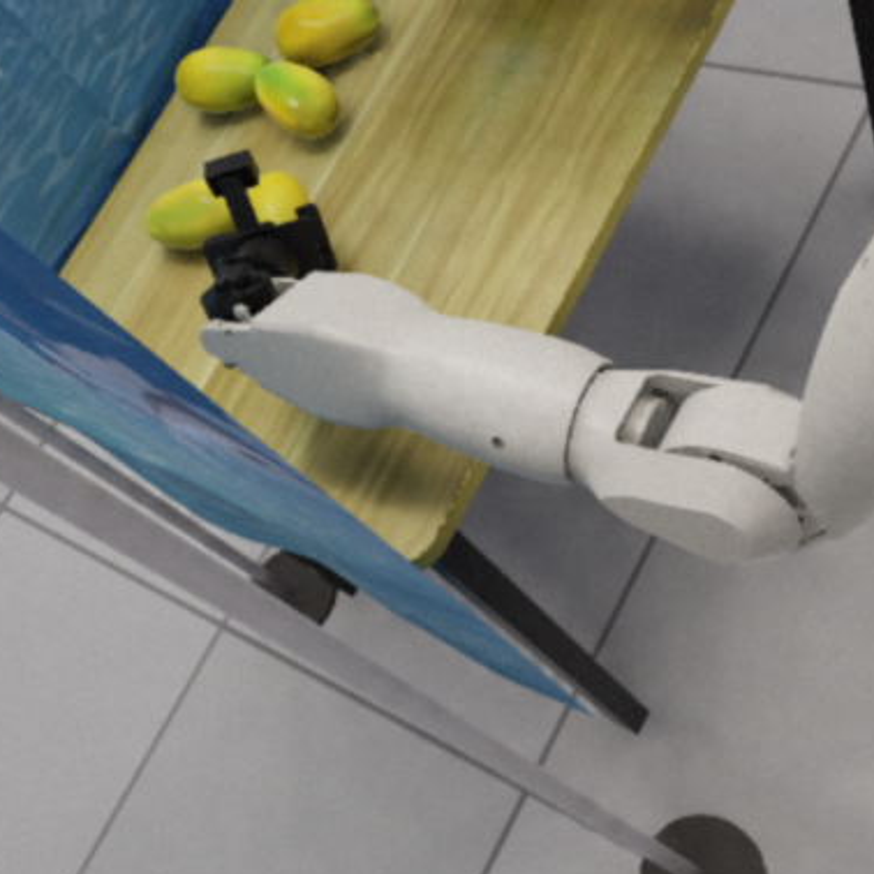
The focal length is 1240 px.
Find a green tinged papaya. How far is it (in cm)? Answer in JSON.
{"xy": [304, 107], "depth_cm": 125.3}
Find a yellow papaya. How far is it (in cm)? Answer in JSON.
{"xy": [230, 79], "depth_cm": 132.7}
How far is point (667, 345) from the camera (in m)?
1.902
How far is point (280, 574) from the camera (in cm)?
199.9
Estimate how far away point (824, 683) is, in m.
1.596
